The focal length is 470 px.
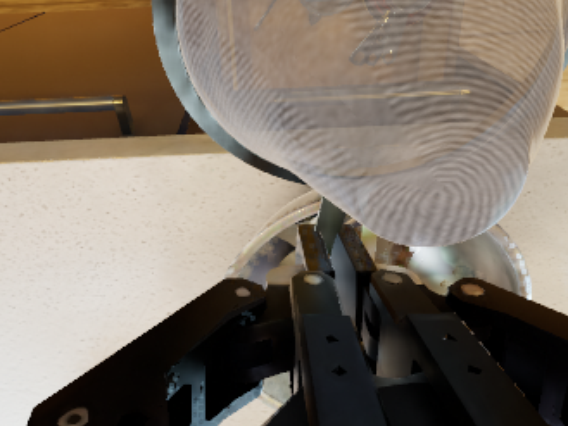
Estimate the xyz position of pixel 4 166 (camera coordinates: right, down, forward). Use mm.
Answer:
(-202, -37, 322)

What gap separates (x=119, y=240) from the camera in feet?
1.196

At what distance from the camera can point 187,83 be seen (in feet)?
0.364

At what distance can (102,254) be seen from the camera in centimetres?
37.1

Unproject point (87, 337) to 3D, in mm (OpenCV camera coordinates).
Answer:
(-174, 100, 419)

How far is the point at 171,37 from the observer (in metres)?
0.102

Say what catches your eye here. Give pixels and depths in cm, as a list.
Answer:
- grey mesh strainer (423, 83): 5.6 cm

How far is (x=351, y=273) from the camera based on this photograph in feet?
0.466

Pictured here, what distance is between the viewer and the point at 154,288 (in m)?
0.393

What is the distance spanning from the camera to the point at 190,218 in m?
0.357

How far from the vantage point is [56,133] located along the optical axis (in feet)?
1.309
